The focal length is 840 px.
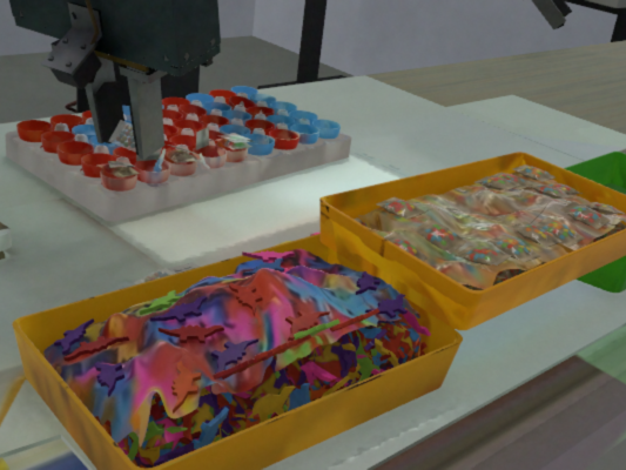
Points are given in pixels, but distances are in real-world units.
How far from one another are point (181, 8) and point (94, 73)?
0.276ft

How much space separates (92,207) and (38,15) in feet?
0.553

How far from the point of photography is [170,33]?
1.691 ft

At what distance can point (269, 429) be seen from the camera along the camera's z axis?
42.1 cm

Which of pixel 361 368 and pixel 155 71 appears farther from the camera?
pixel 155 71

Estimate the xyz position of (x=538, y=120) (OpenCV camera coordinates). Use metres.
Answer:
(0.292, -0.148, 1.083)

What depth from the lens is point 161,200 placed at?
27.70 inches

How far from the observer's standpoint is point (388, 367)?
0.493m

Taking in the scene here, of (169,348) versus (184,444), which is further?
(169,348)

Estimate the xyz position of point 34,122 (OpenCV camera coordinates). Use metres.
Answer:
(-0.256, -0.103, 0.772)

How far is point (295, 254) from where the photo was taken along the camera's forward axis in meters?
0.579

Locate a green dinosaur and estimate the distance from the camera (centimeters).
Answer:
[172,297], 49.9 centimeters

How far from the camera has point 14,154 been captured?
2.484ft

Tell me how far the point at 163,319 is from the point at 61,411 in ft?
0.236

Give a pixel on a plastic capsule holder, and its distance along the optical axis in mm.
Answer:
(298, 156), 812 mm

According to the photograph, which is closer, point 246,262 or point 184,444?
point 184,444

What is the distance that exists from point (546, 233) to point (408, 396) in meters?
0.166

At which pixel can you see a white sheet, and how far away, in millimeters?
(537, 126), 1058 millimeters

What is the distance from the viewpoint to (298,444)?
1.468 ft

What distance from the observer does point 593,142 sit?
1024 mm

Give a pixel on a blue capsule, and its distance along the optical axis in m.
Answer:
(327, 126), 0.874 m
